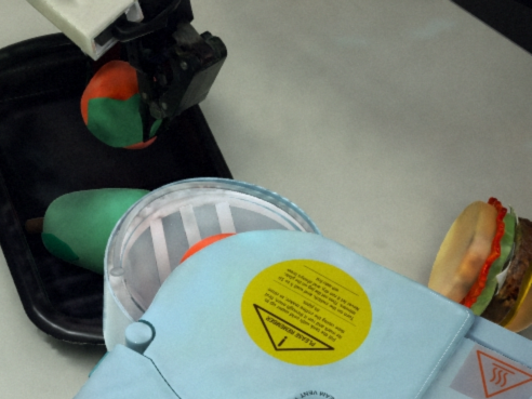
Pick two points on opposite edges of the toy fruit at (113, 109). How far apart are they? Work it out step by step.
Actual span ≈ 5.2 cm
Endpoints: (101, 68), (126, 148)
Span in the image = √((126 − 101)² + (148 − 68)²) = 84 px
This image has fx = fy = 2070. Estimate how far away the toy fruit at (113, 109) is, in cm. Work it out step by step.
Distance = focal length × actual span / span in the image = 2070 × 5.2 / 84 = 128.1 cm
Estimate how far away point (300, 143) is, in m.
1.351
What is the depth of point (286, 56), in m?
1.402
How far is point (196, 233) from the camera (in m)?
1.073
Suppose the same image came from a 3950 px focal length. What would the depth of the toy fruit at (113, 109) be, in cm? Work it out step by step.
Distance = focal length × actual span / span in the image = 3950 × 5.2 / 84 = 244.5 cm
